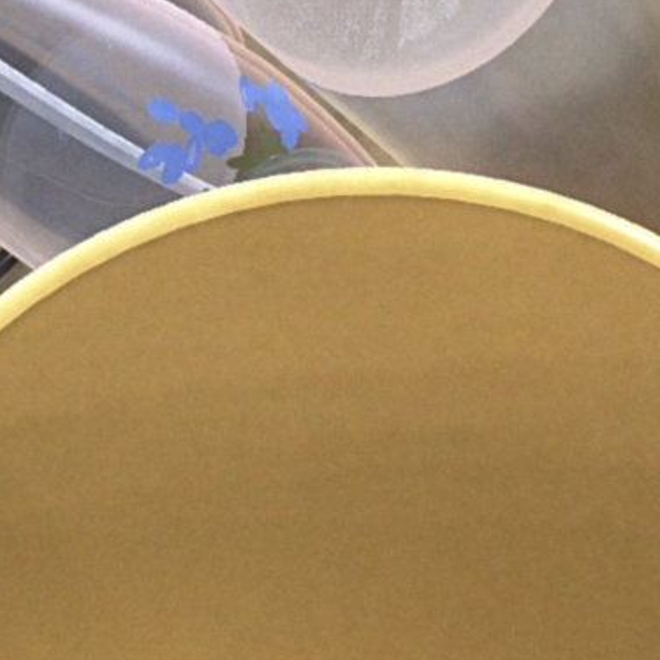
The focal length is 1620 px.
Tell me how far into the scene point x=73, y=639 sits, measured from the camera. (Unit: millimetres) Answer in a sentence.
The range from the camera to point x=73, y=639 is 113 mm.

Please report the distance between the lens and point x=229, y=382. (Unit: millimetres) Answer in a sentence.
Relative to the camera, point x=229, y=382 sits at a depth of 117 mm.

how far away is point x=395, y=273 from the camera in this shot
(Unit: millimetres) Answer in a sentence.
Seen from the camera, point x=395, y=273 lies at a depth of 118 mm.

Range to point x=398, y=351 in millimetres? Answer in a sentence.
The range from the camera to point x=398, y=351 is 117 mm.

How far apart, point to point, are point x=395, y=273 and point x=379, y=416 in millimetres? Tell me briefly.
Straight-line distance, point x=395, y=273 to point x=379, y=416: 11 mm.

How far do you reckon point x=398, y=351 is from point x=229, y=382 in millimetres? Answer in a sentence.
The Euclidean distance from point x=398, y=351 to point x=229, y=382 measures 12 mm.

